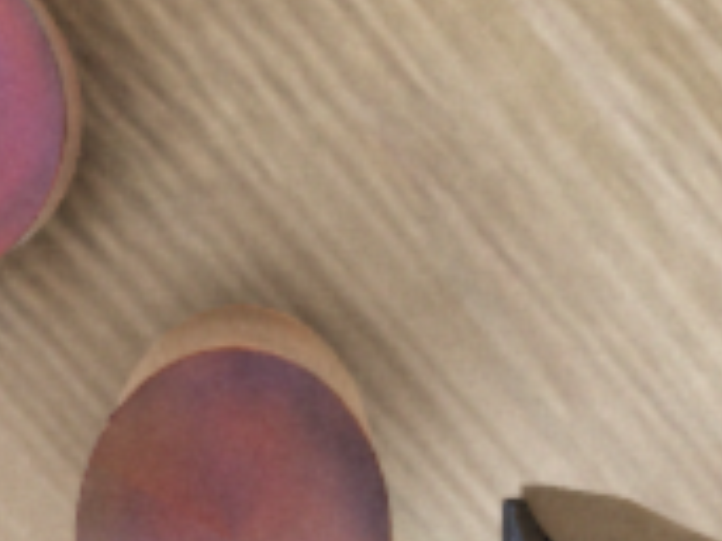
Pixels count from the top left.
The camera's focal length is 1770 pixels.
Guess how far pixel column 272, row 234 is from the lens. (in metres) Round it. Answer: Looks like 0.22 metres.
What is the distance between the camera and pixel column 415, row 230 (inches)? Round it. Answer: About 9 inches from the camera.
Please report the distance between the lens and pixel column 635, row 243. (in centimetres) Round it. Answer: Close to 22 centimetres.
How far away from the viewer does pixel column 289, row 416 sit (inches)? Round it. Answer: About 7 inches from the camera.
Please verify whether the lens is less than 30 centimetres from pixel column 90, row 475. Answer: Yes
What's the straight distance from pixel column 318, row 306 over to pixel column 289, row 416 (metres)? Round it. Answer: 0.04 metres or so.
